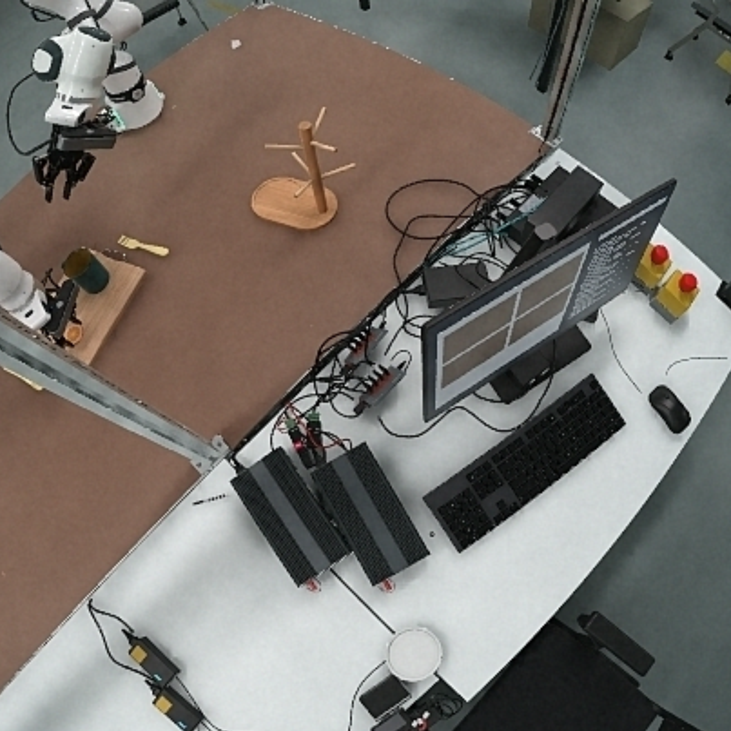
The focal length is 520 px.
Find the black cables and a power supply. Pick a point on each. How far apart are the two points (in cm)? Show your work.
Black cables: at (341, 378), depth ≈ 102.3 cm
Power supply: at (282, 492), depth ≈ 96.1 cm
Gap in the image plane ≈ 24.8 cm
Depth gap = 102.3 - 96.1 = 6.2 cm
Straight-line distance = √(gap in the image plane² + depth gap²) = √(24.8² + 6.2²) = 25.6 cm
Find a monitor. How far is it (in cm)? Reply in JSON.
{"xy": [510, 312], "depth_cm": 69.6}
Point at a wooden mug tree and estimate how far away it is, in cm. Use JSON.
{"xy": [303, 198], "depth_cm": 114.2}
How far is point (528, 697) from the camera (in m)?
1.086
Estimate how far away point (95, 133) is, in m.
0.779
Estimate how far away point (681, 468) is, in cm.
156.7
